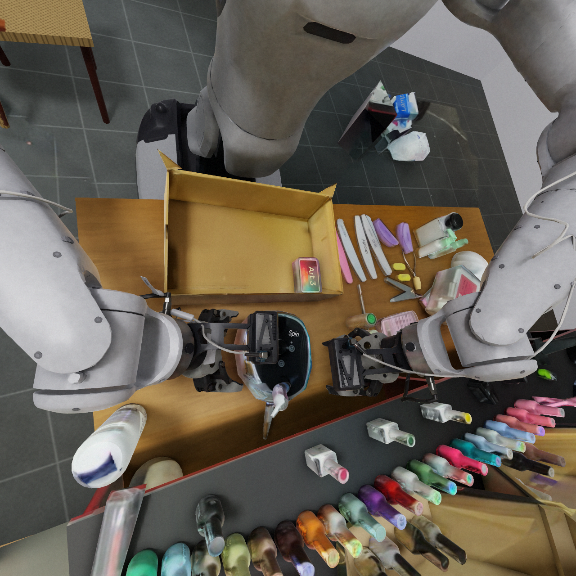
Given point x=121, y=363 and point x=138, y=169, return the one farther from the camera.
point x=138, y=169
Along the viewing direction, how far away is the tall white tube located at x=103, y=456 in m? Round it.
0.28
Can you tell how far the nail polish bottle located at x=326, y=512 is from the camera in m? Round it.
0.37
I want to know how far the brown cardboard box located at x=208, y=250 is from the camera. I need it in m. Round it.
0.57
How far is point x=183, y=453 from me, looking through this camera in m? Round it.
0.48
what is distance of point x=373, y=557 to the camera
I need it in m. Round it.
0.36
